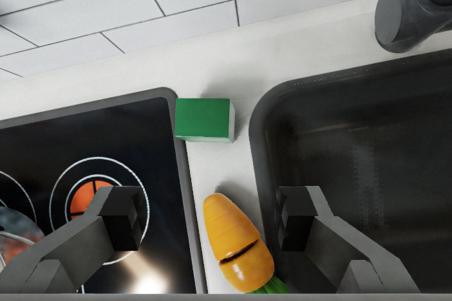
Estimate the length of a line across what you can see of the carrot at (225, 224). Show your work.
Real size ≈ 3.0 cm
Opposite edges: (208, 238), (242, 212)
Apparent size = √((242 − 208)² + (238 − 212)²) = 43 px
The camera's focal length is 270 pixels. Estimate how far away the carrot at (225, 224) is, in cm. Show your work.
Distance = focal length × real size / apparent size = 270 × 3.0 / 43 = 18.8 cm
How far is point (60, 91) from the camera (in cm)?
23.5
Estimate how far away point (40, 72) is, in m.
0.238
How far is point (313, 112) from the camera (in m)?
0.245
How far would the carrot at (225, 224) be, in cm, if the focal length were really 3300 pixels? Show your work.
Distance = focal length × real size / apparent size = 3300 × 3.0 / 43 = 230.2 cm
